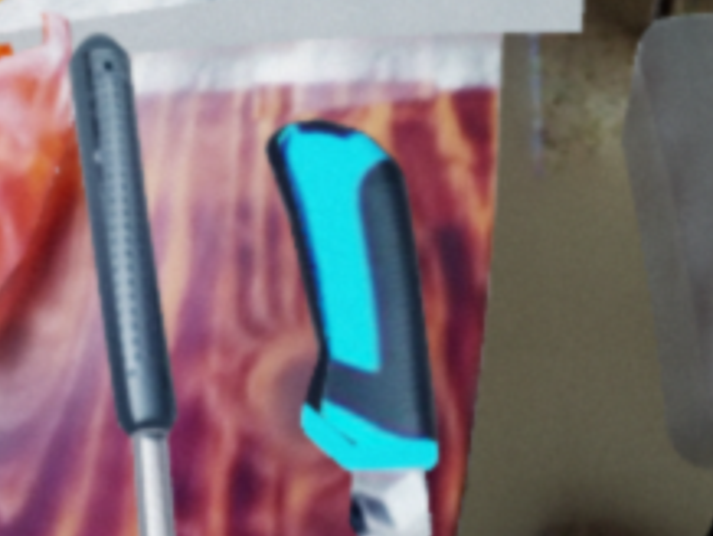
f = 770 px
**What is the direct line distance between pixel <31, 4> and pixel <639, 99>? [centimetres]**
71 centimetres

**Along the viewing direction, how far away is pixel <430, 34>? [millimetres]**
309 millimetres

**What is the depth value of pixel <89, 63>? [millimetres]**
244 millimetres

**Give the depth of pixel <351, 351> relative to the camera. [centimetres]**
25 centimetres

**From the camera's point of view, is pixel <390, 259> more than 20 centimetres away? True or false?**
true

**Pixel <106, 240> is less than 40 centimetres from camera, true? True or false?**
true

